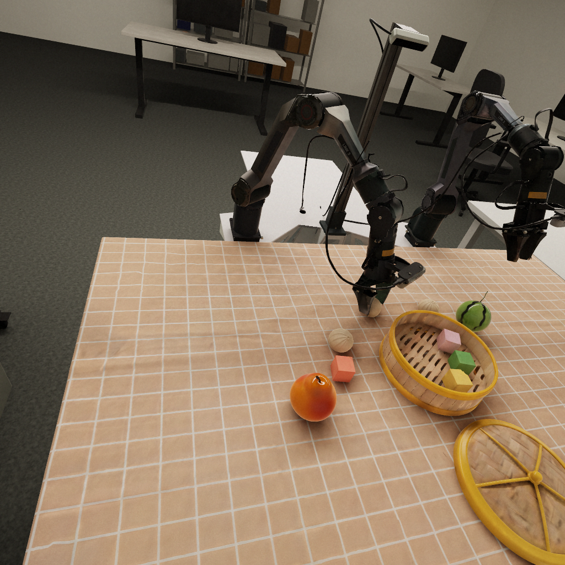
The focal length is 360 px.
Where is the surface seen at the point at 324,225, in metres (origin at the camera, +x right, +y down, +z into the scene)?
(0.136, -0.186, 1.162)

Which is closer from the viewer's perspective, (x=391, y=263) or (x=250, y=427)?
(x=250, y=427)

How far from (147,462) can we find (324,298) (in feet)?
1.674

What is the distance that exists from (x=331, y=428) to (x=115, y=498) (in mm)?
337

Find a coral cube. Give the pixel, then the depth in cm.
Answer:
[340,374], 67.4 cm

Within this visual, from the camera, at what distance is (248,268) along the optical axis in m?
0.901

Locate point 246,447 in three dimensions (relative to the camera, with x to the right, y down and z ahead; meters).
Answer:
(-0.056, 0.259, 0.559)

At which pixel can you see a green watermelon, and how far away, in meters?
(467, 315), 0.841 meters

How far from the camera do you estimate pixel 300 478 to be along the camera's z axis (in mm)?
540

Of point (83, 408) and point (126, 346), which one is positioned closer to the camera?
point (83, 408)

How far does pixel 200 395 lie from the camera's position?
0.611 meters

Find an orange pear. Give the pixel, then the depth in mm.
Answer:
(309, 399), 573 mm

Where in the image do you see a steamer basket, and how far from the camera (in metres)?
(441, 400), 0.658 metres

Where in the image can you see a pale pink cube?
(452, 342)

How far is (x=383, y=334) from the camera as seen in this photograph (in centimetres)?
81.4

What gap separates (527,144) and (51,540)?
1.112 metres

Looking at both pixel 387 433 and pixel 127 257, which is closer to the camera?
pixel 387 433

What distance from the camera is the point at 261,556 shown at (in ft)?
1.500

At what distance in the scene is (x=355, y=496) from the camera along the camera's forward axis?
21.08 inches

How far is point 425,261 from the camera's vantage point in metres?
1.099

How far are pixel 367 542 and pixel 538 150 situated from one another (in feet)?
2.756

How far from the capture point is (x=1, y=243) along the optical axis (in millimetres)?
1868
